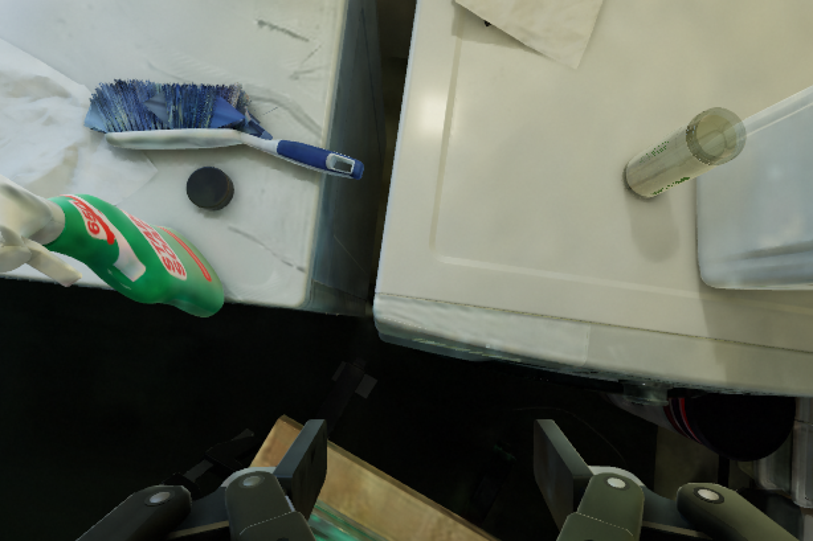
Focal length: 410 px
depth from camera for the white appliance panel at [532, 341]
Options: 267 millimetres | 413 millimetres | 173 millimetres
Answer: 413 millimetres
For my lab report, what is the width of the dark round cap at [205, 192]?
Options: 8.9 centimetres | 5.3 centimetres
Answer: 5.3 centimetres
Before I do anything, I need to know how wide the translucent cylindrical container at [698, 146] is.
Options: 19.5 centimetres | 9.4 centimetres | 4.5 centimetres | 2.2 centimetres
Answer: 4.5 centimetres
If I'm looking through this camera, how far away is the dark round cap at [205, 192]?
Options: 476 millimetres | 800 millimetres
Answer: 476 millimetres
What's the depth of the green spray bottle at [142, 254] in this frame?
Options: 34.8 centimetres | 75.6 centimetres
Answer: 34.8 centimetres
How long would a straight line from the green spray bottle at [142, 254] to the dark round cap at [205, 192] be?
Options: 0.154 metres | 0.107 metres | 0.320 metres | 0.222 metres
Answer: 0.154 metres
